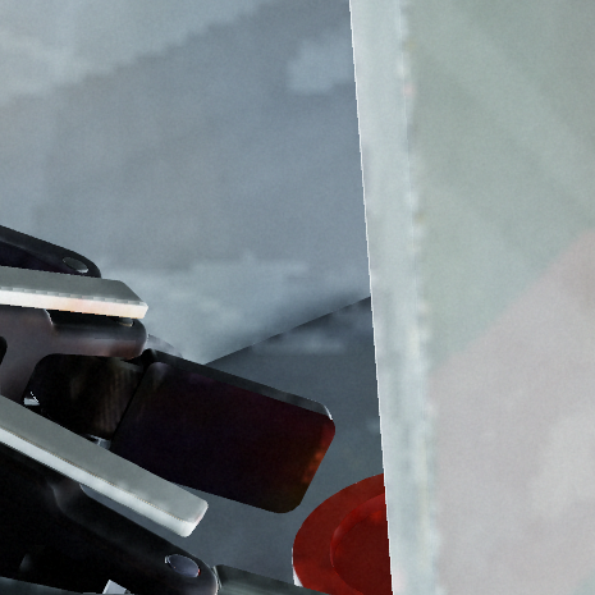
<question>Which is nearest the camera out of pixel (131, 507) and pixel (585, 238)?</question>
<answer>Pixel (585, 238)</answer>
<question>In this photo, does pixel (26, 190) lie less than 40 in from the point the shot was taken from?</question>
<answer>Yes</answer>
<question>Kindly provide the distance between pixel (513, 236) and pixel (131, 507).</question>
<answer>About 3.3 in</answer>
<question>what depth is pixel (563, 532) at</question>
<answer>About 9.2 in</answer>
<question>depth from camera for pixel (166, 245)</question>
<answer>About 19.5 in</answer>
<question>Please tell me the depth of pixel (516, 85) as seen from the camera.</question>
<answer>About 8.0 in</answer>
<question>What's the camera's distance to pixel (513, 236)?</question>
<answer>About 8.3 in</answer>
